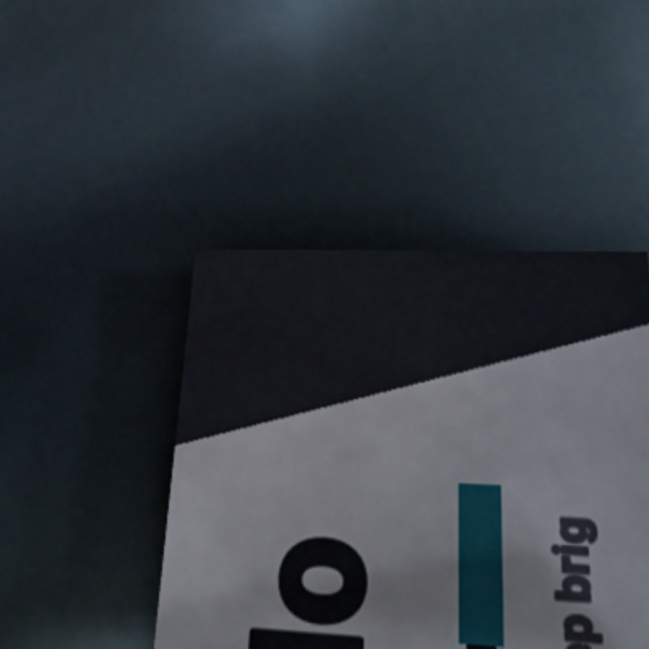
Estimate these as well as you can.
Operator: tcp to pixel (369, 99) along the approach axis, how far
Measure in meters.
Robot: Looks like 0.103 m.
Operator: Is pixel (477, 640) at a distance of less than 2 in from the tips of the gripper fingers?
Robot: Yes
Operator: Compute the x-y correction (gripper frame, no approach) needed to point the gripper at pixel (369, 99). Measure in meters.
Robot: You'd move 0.001 m right and 0.037 m up.
